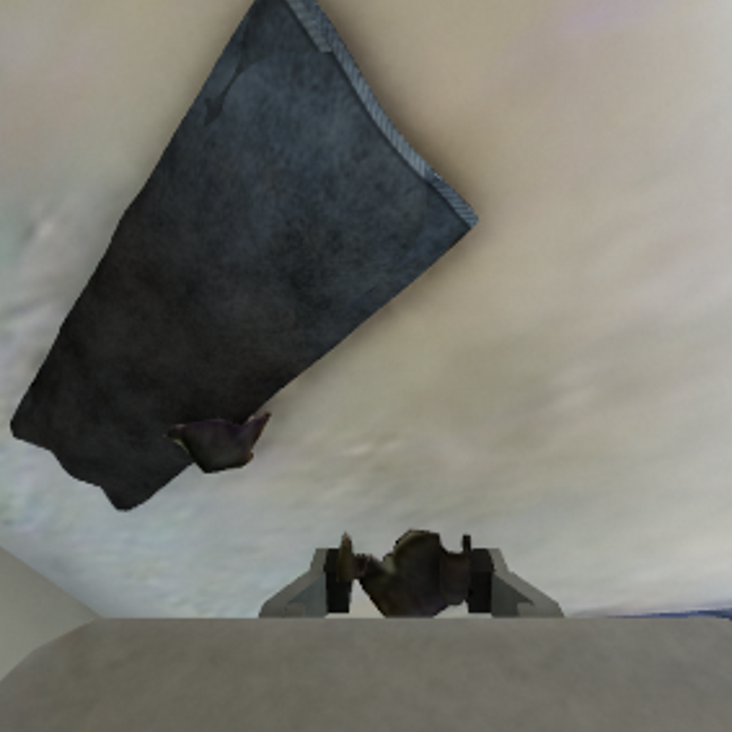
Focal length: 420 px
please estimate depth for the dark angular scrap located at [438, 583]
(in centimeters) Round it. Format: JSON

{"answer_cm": 16}

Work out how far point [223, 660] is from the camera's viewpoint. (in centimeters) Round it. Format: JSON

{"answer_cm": 10}

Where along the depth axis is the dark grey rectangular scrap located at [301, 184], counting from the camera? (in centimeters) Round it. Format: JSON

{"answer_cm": 12}

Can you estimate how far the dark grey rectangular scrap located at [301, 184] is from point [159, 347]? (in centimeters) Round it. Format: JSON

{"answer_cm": 9}

